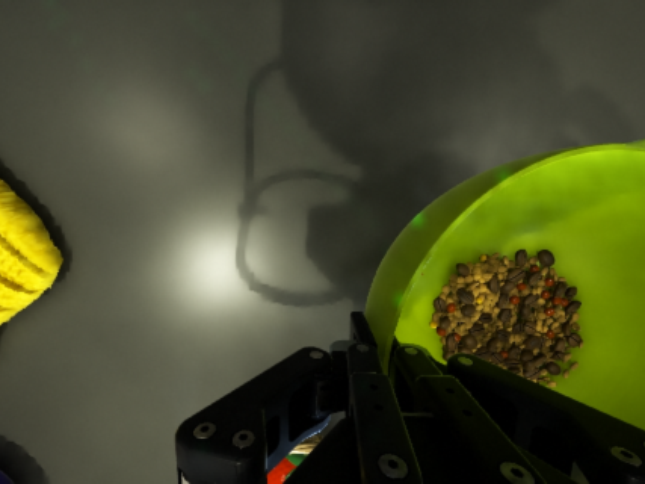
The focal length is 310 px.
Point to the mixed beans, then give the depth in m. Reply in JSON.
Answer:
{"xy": [488, 321], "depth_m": 0.229}

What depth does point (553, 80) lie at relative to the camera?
256mm

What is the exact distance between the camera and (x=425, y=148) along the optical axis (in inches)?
9.98

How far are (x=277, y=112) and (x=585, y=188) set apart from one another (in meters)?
0.198

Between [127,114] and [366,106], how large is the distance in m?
0.180

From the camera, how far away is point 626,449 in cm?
8.1

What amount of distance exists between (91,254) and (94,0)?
184 mm

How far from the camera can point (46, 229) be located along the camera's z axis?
0.227 meters

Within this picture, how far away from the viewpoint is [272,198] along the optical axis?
0.806ft

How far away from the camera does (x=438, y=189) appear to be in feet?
0.853

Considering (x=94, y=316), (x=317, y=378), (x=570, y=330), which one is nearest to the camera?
(x=317, y=378)

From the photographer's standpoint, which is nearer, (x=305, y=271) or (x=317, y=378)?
(x=317, y=378)

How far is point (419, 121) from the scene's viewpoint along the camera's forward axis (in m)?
0.249

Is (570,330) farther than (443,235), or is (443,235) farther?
(570,330)

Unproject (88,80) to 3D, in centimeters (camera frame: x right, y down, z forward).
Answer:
(-17.2, -11.8, 21.7)

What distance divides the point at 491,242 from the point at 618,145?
0.102 m

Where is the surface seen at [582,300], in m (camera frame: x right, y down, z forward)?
(0.171, 0.039, 0.220)

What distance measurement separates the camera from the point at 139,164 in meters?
0.230
